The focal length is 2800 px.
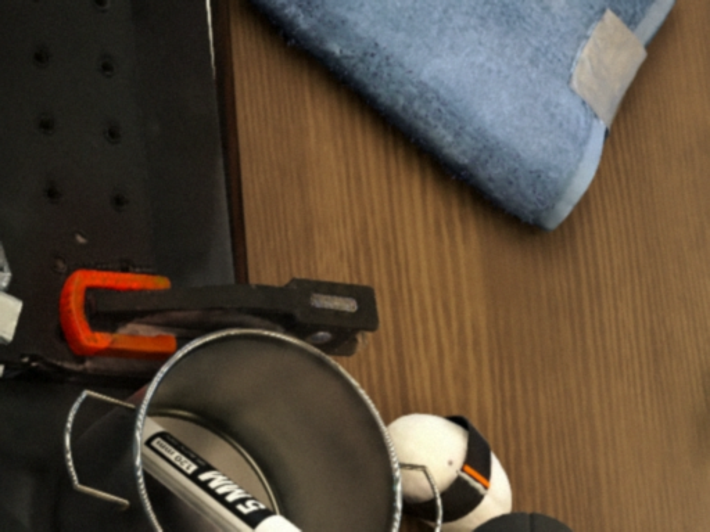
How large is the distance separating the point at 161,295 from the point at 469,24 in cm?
23.0

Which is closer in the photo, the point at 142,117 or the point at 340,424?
the point at 340,424

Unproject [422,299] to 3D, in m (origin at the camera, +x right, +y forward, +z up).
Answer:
(0.026, 1.064, -0.013)

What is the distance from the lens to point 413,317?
1058 mm

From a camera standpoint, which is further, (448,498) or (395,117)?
(395,117)

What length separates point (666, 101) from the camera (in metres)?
1.172

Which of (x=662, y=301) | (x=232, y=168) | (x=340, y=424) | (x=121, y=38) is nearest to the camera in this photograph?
(x=340, y=424)

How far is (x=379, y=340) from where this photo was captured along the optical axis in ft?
3.431

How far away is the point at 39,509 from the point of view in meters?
0.907

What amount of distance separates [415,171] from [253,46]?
0.080 m

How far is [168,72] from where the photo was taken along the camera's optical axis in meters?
0.999

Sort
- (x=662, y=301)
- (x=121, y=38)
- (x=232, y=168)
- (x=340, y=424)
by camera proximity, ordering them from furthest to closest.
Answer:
(x=662, y=301), (x=232, y=168), (x=121, y=38), (x=340, y=424)

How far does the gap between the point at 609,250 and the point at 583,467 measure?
98 mm

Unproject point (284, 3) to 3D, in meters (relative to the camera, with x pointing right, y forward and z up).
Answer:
(-0.027, 1.059, 0.100)

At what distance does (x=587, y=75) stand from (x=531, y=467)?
167mm

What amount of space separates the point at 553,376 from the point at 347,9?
6.42 inches

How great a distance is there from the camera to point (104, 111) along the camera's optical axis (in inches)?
37.90

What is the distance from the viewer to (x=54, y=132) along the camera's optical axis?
3.112 feet

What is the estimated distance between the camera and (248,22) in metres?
1.070

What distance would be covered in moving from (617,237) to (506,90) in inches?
3.27

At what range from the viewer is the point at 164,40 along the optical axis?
100.3cm

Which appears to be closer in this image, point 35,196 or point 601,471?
point 35,196

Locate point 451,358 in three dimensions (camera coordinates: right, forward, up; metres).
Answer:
(0.037, 1.061, -0.035)
